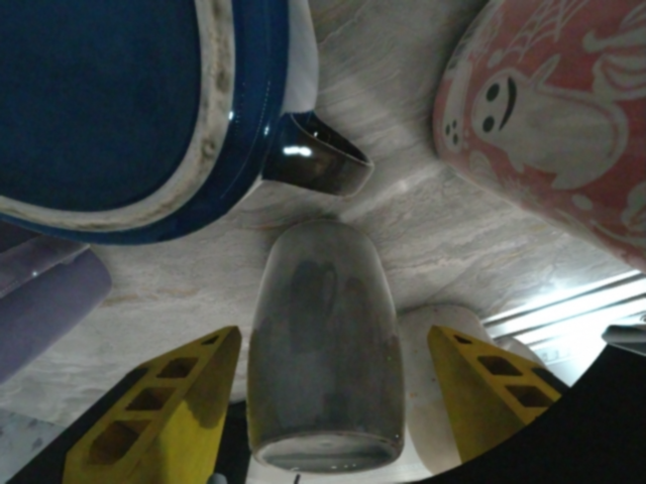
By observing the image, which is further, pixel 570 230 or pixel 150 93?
pixel 570 230

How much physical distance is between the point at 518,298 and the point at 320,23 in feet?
0.772

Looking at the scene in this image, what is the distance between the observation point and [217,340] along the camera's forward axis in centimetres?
9.0

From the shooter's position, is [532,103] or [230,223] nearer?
[532,103]

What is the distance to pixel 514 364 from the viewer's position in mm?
78

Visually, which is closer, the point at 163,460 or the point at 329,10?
the point at 163,460

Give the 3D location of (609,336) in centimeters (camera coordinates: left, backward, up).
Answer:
(-1.4, -1.1, -0.5)

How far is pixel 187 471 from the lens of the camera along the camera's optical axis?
6.7cm

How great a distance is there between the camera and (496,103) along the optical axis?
0.066 metres

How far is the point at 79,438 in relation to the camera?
0.179ft

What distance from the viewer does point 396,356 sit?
8.2cm

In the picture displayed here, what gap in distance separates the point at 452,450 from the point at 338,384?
4.54 inches

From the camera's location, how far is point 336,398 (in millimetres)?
63

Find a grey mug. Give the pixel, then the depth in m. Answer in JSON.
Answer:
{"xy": [332, 415], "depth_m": 0.061}

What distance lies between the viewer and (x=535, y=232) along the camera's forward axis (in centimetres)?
14.4

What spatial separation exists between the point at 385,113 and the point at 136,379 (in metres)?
0.149

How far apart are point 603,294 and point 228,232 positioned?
0.309 metres

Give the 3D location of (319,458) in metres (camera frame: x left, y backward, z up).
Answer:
(0.001, -0.084, -0.086)
